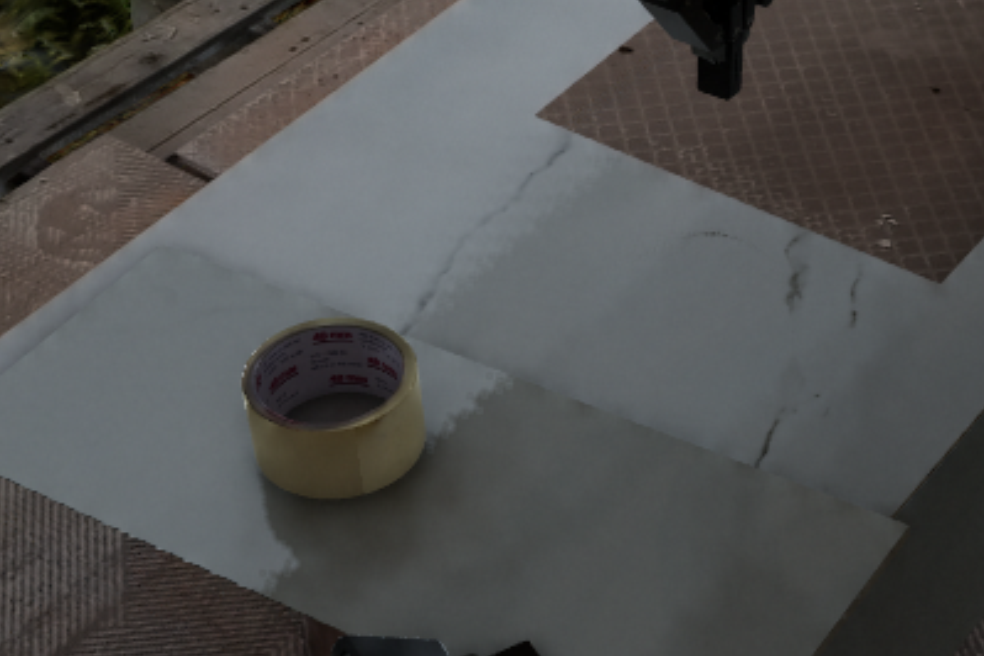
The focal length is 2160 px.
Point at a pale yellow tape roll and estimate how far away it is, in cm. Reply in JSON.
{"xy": [321, 348], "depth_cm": 115.2}
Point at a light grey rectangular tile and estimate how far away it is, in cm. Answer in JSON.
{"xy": [704, 543], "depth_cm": 107.8}
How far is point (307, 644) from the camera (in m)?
1.459
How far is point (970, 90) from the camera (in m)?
1.918
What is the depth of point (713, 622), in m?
1.039
